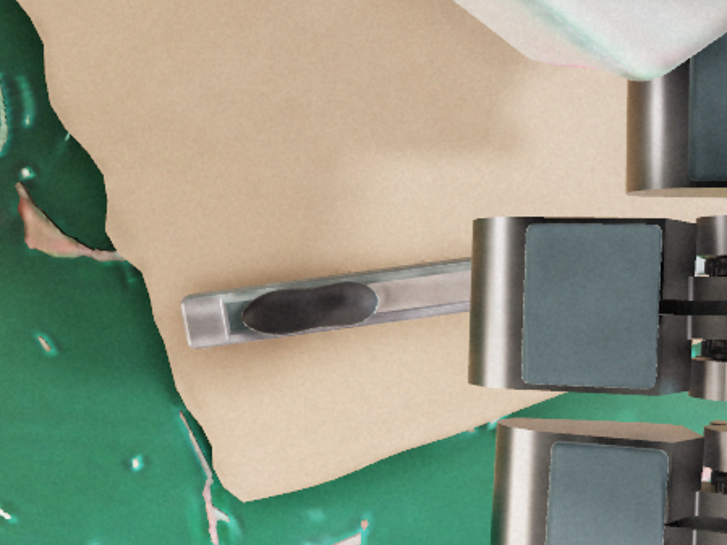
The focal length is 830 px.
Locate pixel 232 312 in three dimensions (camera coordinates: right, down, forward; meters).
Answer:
(-0.030, 0.009, 0.192)

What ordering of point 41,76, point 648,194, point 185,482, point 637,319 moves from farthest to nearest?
point 185,482 → point 41,76 → point 648,194 → point 637,319

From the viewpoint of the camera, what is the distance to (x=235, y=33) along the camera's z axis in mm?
180

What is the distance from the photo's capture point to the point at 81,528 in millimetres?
208

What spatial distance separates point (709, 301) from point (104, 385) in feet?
0.461

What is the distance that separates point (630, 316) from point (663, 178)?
32 mm

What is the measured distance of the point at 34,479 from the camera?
20.4 centimetres

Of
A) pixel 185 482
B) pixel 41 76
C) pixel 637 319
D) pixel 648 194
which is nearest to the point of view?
pixel 637 319

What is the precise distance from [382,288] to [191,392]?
0.052m

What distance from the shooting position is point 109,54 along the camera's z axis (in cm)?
17.9

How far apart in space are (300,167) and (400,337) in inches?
1.83

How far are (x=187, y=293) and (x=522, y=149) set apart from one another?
0.083 m

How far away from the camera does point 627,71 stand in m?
0.111

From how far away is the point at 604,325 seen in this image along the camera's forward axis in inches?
4.39

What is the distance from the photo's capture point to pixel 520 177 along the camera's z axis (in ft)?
0.632

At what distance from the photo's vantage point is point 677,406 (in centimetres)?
22.0

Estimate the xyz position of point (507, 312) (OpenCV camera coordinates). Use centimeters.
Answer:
(2.0, 0.6, 11.7)

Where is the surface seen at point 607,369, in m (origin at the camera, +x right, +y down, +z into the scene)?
(0.033, 0.013, 0.111)

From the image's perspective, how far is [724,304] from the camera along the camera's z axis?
0.119 m

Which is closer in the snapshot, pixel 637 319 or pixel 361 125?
pixel 637 319

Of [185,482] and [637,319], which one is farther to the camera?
[185,482]

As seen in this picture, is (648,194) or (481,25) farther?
(481,25)

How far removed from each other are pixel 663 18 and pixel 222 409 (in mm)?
134
